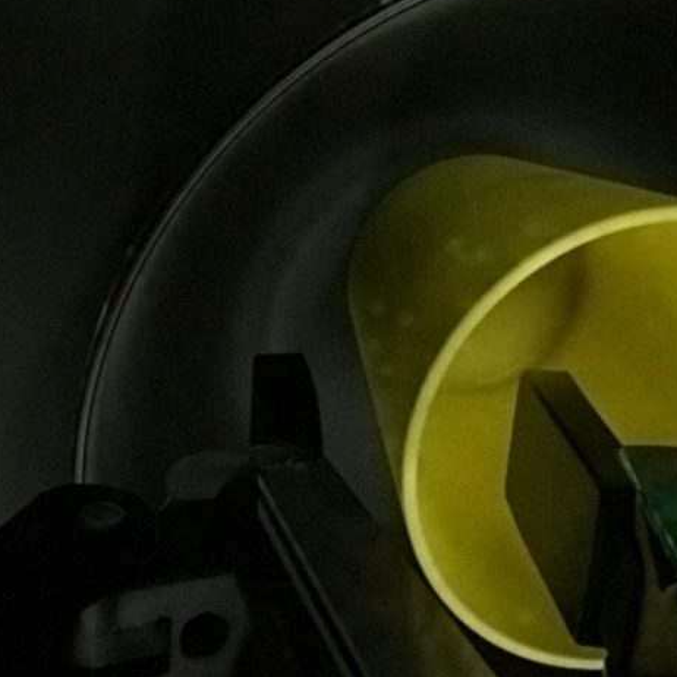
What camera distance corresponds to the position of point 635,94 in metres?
0.242

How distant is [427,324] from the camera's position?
180mm

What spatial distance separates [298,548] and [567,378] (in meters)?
0.079

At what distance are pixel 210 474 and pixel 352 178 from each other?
0.117 meters

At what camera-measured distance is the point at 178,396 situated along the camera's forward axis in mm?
242

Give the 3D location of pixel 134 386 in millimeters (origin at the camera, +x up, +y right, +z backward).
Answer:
(-9, -40, -225)

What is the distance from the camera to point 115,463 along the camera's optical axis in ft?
0.715

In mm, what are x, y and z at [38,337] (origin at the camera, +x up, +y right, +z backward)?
(0, -64, -246)

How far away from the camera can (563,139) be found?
25.1 cm

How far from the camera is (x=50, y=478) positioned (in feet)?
0.848

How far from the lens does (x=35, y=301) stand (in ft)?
0.795

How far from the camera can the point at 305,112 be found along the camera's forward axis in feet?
0.733

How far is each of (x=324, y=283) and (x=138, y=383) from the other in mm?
48

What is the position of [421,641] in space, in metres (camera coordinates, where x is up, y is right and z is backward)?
(-0.023, 0.006, -0.090)

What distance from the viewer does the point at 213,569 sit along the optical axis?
122 millimetres
